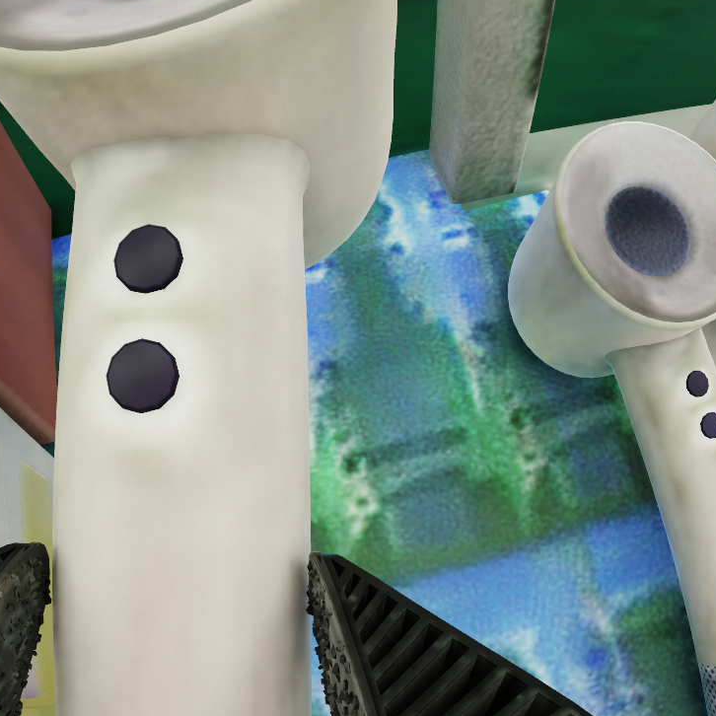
How far off is the grey metal post near 505,23 from whoever took this picture (inches)?
Maybe 9.7 inches.
What side-to-side motion aligns the claw with the grey metal post near 505,23 (inches)?
4.4 inches right, roughly.
